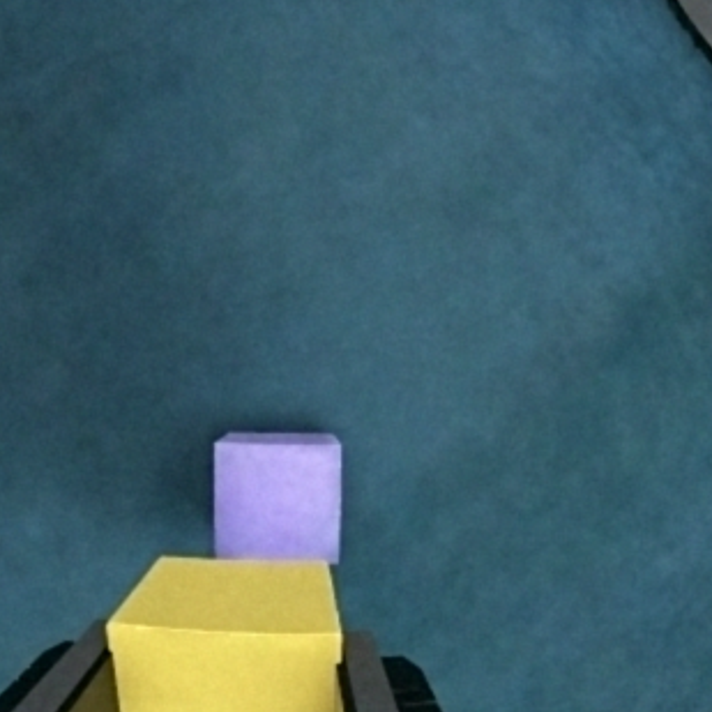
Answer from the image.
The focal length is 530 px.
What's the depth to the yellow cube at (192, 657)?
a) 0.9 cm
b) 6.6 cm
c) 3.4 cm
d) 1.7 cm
b
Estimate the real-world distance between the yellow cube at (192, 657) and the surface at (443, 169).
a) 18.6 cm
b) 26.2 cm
a
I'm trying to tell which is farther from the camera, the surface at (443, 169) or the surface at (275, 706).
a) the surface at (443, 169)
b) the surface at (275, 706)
a
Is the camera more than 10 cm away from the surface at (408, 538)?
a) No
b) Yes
b
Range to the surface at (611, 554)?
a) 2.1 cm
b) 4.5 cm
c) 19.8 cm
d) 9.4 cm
c
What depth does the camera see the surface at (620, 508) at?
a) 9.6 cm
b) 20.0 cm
b
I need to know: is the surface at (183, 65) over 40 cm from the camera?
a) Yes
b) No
b
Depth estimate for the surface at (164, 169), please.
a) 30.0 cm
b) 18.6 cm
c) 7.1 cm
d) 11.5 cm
b
